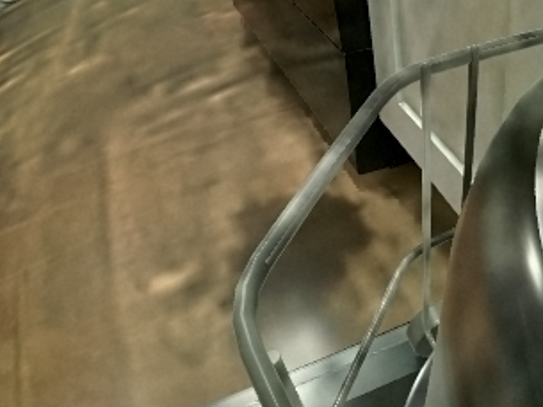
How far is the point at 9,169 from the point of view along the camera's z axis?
1.028 meters

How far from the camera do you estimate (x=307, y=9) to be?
64.9 cm

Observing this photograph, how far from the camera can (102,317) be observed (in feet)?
2.177

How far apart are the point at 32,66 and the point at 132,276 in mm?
1065

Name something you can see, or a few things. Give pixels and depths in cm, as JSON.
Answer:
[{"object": "dishwasher rack", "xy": [278, 391], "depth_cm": 9.1}]

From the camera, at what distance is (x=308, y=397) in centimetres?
28.2

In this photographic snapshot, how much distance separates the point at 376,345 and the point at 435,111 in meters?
0.245

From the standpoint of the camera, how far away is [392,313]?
0.556m

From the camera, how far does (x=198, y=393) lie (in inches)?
21.49

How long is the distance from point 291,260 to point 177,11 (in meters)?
1.039

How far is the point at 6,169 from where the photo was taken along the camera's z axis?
103.4cm

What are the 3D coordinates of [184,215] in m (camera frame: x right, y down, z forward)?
(-0.130, 0.017, 0.762)

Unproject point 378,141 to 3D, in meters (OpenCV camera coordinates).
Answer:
(0.135, -0.081, 0.647)

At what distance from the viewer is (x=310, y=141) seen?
2.679 ft
